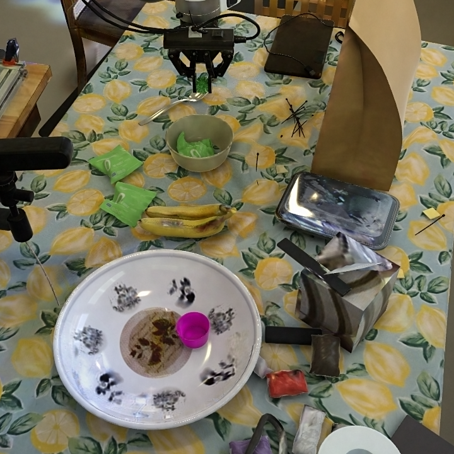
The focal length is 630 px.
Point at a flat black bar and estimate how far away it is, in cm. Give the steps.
Position in the image: (297, 251)
Opposite edges: (280, 241), (347, 293)
Apparent size = √((347 − 280)² + (293 − 241)²) = 85 px
True size ≈ 14.5 cm
Distance from the camera = focal length × true size ÷ apparent size = 630 × 14.5 ÷ 85 = 107.5 cm
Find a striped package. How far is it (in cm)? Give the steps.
Position in the image: (349, 325)
Opposite edges: (318, 328), (371, 249)
Apparent size = √((371 − 318)² + (328 − 249)²) = 95 px
True size ≈ 16.2 cm
Distance from the camera = focal length × true size ÷ apparent size = 630 × 16.2 ÷ 95 = 107.4 cm
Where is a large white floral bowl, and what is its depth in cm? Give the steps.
Position in the image: (156, 376)
Opposite edges: (55, 365), (259, 314)
Apparent size = √((259 − 55)² + (365 − 314)²) = 210 px
True size ≈ 33.6 cm
Distance from the camera = focal length × true size ÷ apparent size = 630 × 33.6 ÷ 210 = 100.8 cm
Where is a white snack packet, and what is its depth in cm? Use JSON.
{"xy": [314, 427], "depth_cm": 95.5}
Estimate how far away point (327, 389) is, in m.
1.03
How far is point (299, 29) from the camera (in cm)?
171.4
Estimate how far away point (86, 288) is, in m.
1.10
